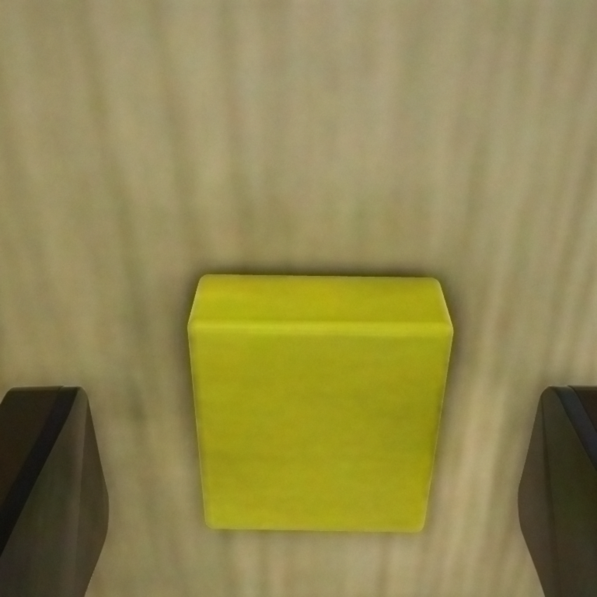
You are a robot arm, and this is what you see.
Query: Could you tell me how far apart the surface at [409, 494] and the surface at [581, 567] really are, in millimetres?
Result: 24 millimetres
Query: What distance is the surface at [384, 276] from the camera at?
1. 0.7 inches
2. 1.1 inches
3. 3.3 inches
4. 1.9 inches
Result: 3
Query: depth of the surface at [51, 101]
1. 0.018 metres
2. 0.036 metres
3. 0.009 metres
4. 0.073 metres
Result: 4
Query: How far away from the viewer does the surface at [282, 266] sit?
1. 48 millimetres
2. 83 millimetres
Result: 2
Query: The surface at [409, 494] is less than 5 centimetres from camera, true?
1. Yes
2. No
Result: 2
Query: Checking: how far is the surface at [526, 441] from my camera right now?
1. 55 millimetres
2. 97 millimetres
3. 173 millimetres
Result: 2
